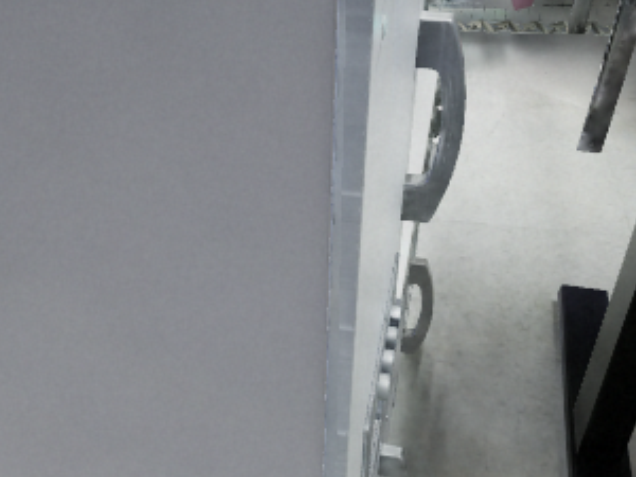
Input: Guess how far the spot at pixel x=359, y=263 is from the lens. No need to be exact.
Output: 24 cm
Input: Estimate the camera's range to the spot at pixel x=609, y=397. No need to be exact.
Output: 91 cm
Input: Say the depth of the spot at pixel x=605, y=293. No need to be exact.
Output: 123 cm
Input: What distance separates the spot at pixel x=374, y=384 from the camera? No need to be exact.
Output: 39 cm
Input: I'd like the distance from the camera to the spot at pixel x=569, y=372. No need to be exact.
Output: 109 cm
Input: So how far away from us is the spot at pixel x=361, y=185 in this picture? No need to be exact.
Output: 22 cm
